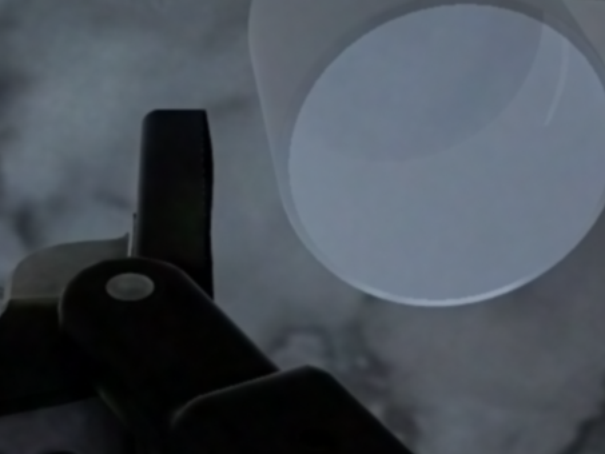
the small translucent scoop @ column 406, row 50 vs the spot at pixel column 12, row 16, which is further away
Looks like the spot at pixel column 12, row 16.
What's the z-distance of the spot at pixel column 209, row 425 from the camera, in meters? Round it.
Depth: 0.10 meters.
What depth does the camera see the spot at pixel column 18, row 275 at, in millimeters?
Estimated at 131 millimeters.
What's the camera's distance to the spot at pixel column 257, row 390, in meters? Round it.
Its depth is about 0.10 meters.
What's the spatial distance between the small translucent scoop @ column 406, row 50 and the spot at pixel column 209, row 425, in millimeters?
It comes to 86 millimeters.
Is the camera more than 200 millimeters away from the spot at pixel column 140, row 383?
No.
